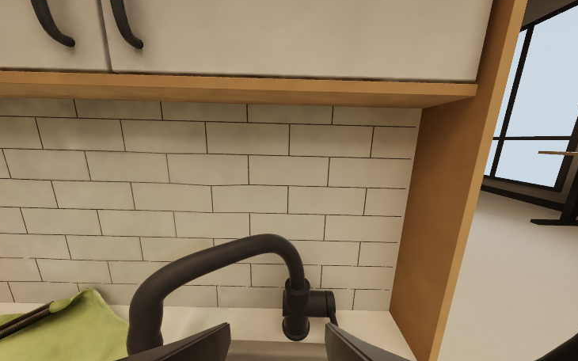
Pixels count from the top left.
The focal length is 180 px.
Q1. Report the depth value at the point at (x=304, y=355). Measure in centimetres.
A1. around 20.9 cm

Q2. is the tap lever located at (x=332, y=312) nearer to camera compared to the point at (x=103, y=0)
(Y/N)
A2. N

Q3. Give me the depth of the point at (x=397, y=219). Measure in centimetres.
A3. around 23.6 cm

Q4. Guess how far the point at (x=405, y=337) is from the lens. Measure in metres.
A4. around 0.229 m

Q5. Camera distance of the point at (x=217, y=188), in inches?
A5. around 9.1 in

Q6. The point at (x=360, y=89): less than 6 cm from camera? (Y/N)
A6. N

